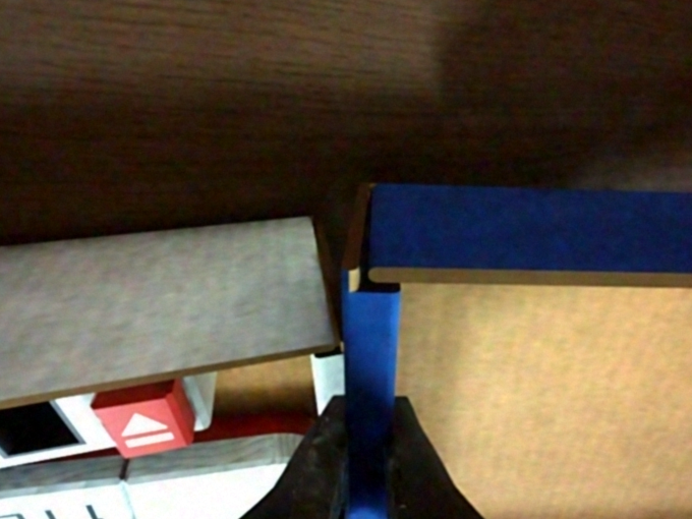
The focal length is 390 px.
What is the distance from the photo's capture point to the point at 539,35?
11.0cm

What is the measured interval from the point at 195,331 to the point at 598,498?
0.159 m

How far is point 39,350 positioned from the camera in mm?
90

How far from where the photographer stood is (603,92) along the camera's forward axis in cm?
12.3

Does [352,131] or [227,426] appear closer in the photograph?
[352,131]

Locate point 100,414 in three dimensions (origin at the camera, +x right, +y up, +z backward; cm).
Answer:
(-6.4, -4.1, -11.3)

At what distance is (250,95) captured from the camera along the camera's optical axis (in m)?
0.110

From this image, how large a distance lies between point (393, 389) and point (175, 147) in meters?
0.092

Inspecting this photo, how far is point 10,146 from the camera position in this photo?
0.110 meters

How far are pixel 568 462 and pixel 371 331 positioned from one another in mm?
122

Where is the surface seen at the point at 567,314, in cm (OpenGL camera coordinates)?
(6.2, -1.5, -10.2)

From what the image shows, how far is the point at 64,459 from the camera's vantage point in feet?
0.544

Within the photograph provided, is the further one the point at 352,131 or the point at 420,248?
the point at 352,131

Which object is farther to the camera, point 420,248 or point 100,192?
point 100,192

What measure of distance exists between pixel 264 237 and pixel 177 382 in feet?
0.160

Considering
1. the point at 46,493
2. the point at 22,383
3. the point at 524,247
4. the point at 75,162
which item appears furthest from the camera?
the point at 46,493

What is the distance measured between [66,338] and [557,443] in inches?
5.72

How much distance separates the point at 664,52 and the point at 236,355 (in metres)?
0.160

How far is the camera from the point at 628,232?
0.209 feet

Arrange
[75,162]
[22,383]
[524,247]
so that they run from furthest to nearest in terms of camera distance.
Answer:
[75,162], [22,383], [524,247]

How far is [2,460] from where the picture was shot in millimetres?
131

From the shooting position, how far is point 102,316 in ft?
0.321

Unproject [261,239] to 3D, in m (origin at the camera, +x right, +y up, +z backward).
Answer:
(-0.025, 0.006, -0.122)
